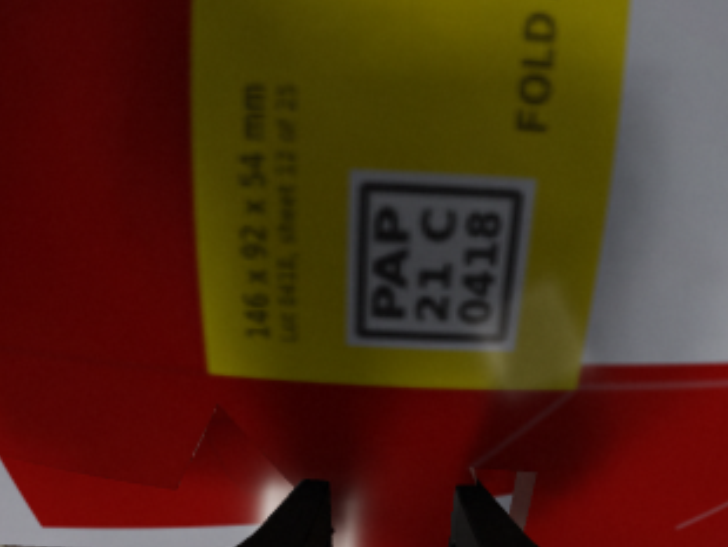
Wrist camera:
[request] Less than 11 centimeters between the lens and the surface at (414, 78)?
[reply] Yes
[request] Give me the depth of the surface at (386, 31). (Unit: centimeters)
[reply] 7.0 centimeters, roughly.
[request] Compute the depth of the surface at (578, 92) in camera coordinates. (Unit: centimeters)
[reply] Around 7.1 centimeters.
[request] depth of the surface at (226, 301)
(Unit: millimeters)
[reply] 86 millimeters.
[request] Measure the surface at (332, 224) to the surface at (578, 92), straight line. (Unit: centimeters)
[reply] Just about 3.6 centimeters.
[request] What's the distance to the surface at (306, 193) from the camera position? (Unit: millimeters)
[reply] Maybe 79 millimeters.
